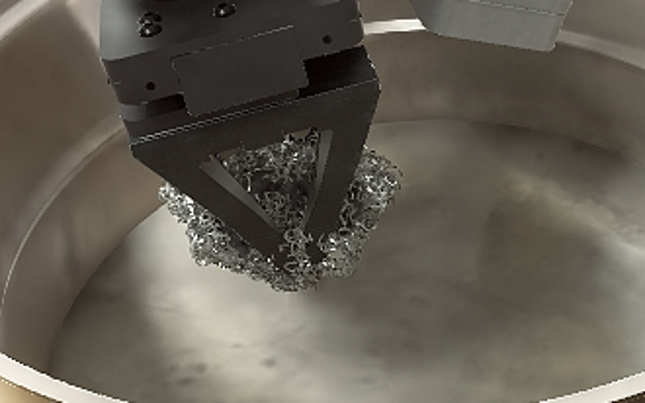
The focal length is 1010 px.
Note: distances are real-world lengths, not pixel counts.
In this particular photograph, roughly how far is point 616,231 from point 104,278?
0.733 feet

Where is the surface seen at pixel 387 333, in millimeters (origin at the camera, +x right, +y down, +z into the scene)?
(26, 53, 404)

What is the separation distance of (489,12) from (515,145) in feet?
0.696

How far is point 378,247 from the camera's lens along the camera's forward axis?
44.4 centimetres

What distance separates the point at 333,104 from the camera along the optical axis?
0.885 feet

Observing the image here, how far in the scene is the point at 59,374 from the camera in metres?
0.400

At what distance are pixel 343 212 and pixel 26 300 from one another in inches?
5.62

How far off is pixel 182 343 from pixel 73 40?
129 millimetres

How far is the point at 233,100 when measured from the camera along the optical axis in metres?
0.257

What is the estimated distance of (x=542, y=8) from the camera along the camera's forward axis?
0.280 meters

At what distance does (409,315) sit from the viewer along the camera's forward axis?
1.340 feet

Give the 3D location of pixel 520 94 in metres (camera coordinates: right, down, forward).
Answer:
(0.095, -0.051, 0.482)

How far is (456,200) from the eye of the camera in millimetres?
463

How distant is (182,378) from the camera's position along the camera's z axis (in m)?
0.397

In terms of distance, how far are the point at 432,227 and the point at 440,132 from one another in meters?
0.069

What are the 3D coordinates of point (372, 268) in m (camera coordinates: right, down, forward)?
(0.021, 0.029, 0.431)

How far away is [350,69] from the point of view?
0.899 ft

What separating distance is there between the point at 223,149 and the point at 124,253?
19.4 centimetres
